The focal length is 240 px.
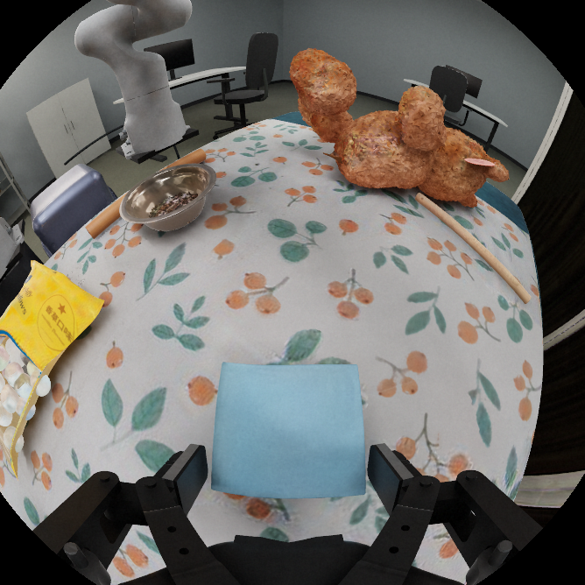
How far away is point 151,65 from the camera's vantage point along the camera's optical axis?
0.266 meters

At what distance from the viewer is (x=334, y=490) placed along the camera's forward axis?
0.088 meters

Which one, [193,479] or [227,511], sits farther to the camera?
[227,511]

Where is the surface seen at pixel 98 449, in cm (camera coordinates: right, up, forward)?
(-17.2, -14.2, 13.3)

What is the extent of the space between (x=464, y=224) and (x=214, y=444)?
418mm

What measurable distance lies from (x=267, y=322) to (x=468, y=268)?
0.264 meters

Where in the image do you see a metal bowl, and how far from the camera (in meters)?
[188,176], 0.298 meters

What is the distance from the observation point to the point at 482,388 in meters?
0.175

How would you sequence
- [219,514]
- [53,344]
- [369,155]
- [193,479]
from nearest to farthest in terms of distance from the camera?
[193,479] < [219,514] < [53,344] < [369,155]

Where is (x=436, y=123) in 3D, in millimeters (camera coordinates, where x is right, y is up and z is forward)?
(164, 188, 190)

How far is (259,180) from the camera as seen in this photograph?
1.105 feet

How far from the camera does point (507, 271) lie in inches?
9.52

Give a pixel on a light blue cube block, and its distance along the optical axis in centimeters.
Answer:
[266,440], 10.1 centimeters

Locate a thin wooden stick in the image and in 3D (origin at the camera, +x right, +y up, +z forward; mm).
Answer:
(511, 279), at (305, 17, 237)

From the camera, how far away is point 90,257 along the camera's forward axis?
25.2 centimetres

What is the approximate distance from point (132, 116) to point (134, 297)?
17.46 inches

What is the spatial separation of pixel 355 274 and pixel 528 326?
26.2 cm

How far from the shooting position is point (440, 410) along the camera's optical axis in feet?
0.550

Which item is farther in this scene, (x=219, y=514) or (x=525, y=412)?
(x=525, y=412)

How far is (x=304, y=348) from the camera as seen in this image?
199 mm

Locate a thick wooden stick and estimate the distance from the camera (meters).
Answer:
[95, 226], 0.258 meters

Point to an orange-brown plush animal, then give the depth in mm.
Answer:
(427, 153), 254 mm
